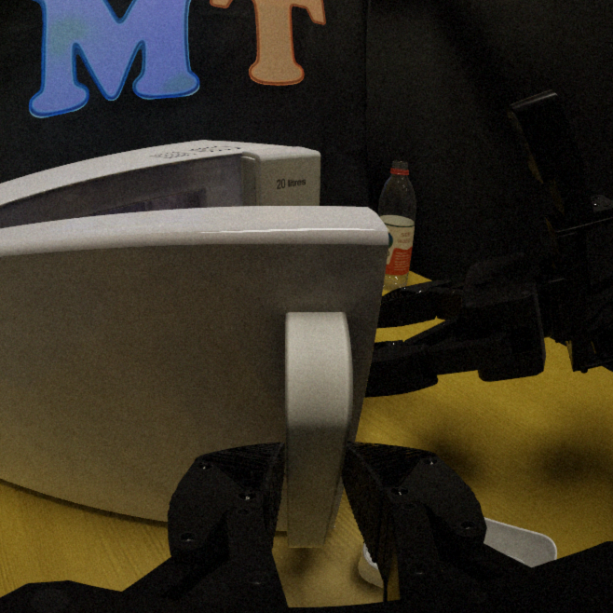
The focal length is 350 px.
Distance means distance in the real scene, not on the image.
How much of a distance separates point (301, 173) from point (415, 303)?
16.9 centimetres

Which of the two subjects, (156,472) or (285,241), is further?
(156,472)

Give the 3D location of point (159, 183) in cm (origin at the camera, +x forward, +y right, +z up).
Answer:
(27.4, -12.9, 10.8)

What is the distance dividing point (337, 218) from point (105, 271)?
8.9 centimetres

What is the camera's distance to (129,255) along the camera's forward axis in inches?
4.44

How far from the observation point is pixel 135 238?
11.1 cm

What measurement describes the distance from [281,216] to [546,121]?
146 millimetres

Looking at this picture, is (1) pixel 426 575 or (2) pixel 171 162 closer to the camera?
(1) pixel 426 575

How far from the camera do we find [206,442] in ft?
0.55

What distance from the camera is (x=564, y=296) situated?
16.4 cm

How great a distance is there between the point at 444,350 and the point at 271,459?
0.418 ft

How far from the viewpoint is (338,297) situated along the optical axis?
0.411 ft

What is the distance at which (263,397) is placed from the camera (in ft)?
0.49

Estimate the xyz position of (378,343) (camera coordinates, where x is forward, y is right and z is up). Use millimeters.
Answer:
(229, 48, -25)

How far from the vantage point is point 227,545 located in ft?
0.21

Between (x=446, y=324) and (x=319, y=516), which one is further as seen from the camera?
(x=446, y=324)

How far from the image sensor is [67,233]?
0.11 meters
